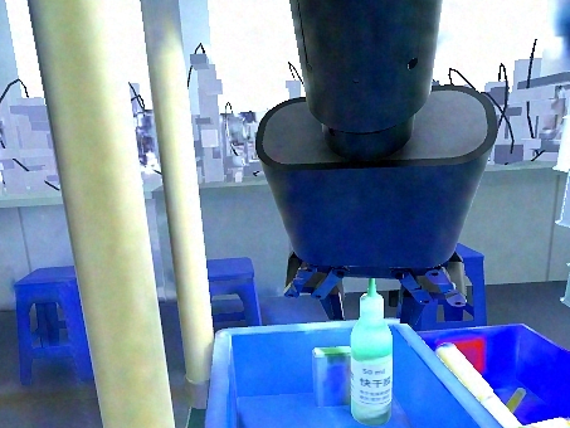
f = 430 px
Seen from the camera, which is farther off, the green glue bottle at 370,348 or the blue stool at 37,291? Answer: the blue stool
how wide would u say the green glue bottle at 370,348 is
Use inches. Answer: 1.4 in
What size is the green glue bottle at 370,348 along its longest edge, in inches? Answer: 3.8 in
